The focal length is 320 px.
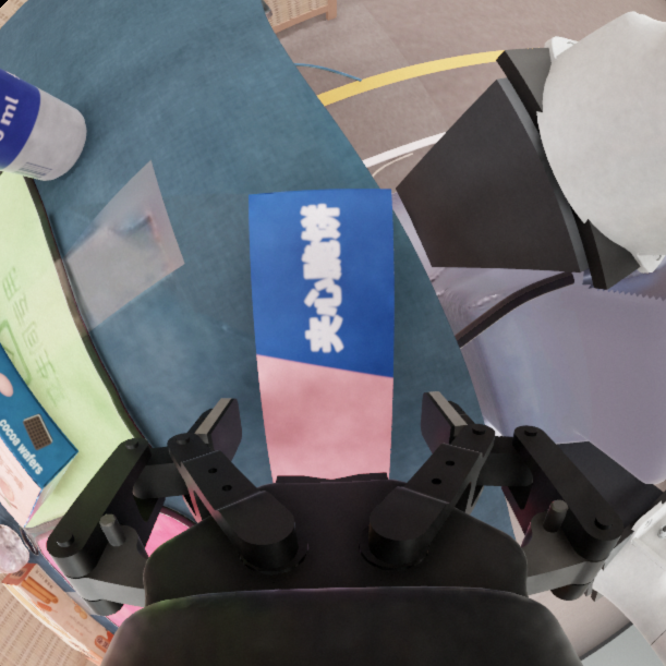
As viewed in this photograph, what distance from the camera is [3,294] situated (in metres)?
0.159

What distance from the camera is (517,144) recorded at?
0.554 ft

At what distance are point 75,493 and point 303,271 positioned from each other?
0.275m

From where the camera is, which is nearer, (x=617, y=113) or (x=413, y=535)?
(x=413, y=535)

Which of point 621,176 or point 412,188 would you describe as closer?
point 621,176

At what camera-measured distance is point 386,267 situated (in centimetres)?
11.8

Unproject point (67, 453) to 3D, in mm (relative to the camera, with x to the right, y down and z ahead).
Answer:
(-198, 89, 172)

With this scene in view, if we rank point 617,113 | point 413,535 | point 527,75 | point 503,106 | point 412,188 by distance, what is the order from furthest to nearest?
1. point 412,188
2. point 503,106
3. point 527,75
4. point 617,113
5. point 413,535

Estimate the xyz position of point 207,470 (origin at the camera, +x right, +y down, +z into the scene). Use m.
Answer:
(-0.033, 0.036, 0.075)

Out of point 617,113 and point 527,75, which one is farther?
point 527,75

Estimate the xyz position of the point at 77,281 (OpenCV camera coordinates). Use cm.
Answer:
(-16.6, -3.4, 16.3)

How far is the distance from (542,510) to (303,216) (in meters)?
0.125

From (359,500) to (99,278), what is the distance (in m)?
0.192

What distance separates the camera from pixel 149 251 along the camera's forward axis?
0.162 meters

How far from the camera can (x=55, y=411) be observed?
7.00 inches

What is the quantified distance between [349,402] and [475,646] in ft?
0.367

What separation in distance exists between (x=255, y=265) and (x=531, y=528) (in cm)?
12.2

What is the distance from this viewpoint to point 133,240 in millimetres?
160

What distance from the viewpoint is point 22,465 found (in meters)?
0.131

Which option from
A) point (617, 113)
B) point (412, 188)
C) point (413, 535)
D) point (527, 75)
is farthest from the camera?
point (412, 188)

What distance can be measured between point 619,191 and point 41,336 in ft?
1.239

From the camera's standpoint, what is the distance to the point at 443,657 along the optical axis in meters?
0.016

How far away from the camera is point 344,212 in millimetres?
114
